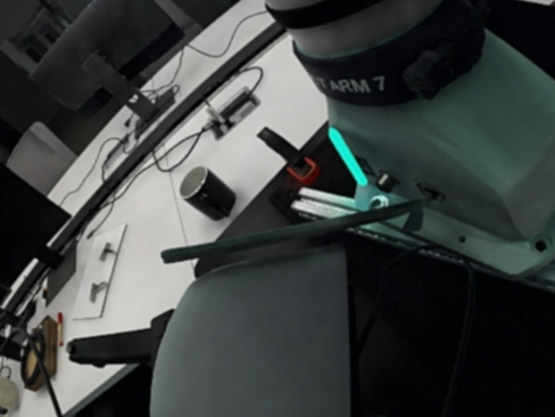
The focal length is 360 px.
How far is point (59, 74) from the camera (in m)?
1.163
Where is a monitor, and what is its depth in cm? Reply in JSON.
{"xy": [80, 71], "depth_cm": 117.3}
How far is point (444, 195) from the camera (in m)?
0.225
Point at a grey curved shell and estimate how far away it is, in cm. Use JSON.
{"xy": [242, 343], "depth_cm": 15.5}
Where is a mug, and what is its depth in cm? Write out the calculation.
Location: (195, 182)
Opposite edges: (196, 209), (221, 179)
Span in pixels = sqrt((221 - 196)^2 + (209 - 179)^2) = 39 px
Real span: about 8.2 cm
Depth = focal length * real span / span in pixels = 360 * 8.2 / 39 = 75.7 cm
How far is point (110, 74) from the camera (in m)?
1.154
